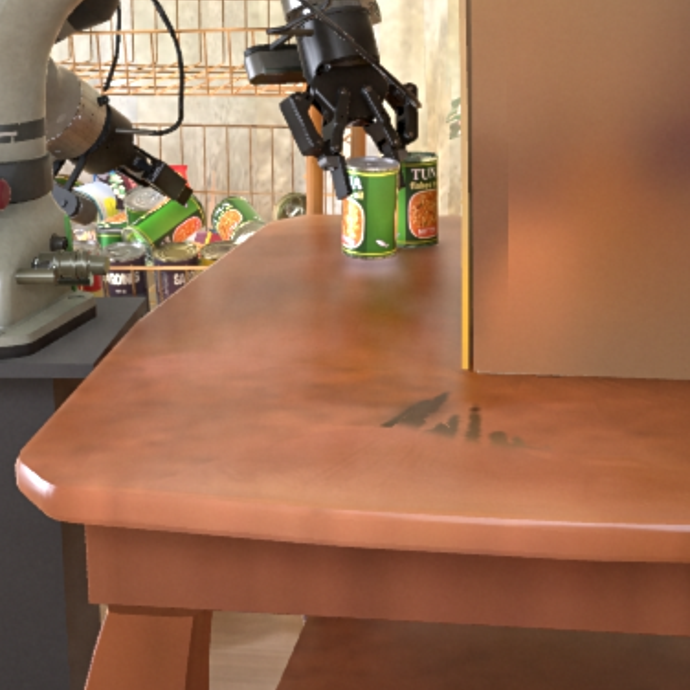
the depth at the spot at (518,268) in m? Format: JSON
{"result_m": 1.21}

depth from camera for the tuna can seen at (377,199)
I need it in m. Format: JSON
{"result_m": 1.57}

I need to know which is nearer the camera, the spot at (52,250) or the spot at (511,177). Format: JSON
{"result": "spot at (511,177)"}

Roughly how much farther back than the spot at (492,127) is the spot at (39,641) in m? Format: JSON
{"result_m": 0.35}

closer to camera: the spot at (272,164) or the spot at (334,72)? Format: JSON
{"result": "spot at (334,72)"}

